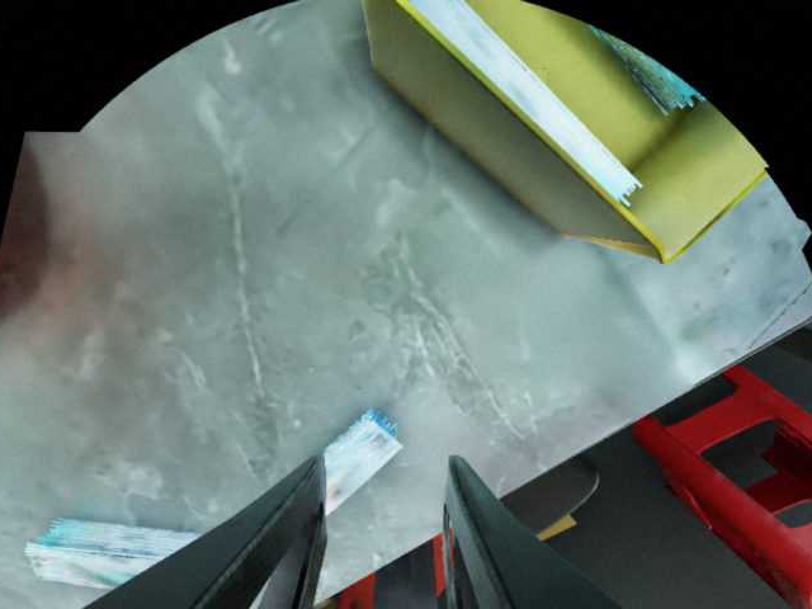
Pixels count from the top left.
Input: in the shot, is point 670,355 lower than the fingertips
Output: no
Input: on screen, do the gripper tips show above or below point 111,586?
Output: above
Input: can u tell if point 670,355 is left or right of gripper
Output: right
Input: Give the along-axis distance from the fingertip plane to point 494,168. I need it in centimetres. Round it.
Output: 6 centimetres
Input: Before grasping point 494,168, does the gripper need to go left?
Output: no
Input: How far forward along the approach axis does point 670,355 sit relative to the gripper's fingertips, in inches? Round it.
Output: 3 inches
